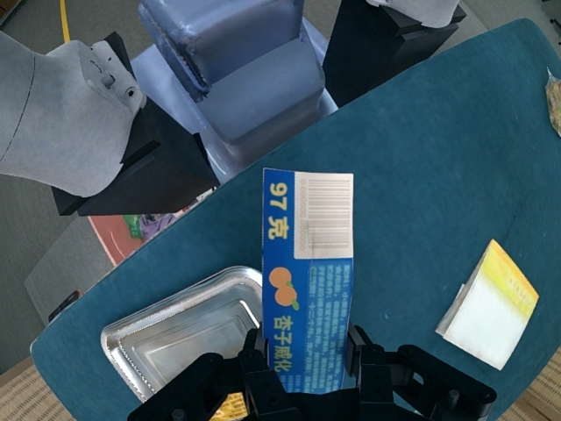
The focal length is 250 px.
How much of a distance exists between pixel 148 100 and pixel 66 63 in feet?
0.610

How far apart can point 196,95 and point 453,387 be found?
47.1 cm

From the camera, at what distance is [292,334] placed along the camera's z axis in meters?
0.125

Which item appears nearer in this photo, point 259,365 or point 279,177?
point 259,365

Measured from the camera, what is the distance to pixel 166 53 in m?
0.327

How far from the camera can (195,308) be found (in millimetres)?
258

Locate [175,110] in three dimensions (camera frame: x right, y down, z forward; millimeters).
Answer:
(-286, -272, 612)

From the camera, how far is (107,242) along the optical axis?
66.3 cm

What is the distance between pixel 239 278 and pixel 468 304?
0.289 meters

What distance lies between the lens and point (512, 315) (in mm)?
251

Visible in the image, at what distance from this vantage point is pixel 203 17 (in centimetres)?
23.1

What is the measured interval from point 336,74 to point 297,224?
0.514 m

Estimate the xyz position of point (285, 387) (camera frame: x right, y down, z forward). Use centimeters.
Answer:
(0.3, 10.6, 12.6)

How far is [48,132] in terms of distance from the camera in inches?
5.34

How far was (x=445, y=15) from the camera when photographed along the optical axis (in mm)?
220

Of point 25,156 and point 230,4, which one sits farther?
point 230,4

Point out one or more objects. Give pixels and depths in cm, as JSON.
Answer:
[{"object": "blue long box", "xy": [294, 315], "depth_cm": 12.5}]

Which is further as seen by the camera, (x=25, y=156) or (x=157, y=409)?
(x=25, y=156)
